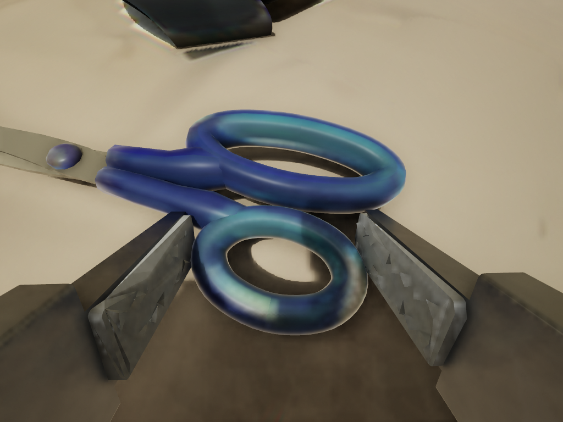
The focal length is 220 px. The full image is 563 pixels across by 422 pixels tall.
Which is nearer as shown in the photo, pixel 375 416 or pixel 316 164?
pixel 375 416

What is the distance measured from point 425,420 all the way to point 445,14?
23.7cm

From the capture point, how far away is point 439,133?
116 millimetres

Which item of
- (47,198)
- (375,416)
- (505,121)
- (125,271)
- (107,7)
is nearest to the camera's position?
(125,271)

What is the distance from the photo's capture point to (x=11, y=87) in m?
0.12

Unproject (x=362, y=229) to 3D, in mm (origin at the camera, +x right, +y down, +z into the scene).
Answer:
(25, 6, 67)

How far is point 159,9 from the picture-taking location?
11.8 centimetres

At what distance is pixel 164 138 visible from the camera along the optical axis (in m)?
0.11

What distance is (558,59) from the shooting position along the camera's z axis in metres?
0.14

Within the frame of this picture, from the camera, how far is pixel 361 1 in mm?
160

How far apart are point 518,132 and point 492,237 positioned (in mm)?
68

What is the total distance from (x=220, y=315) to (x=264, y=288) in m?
0.02

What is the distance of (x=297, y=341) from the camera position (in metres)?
0.08

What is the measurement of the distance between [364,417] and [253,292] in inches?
2.26

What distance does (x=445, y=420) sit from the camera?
0.234 feet

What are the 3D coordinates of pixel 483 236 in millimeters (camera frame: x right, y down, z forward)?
(87, 11, 95)

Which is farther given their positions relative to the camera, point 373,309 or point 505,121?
point 505,121

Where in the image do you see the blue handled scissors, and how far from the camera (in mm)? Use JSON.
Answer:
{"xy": [220, 227], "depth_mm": 65}
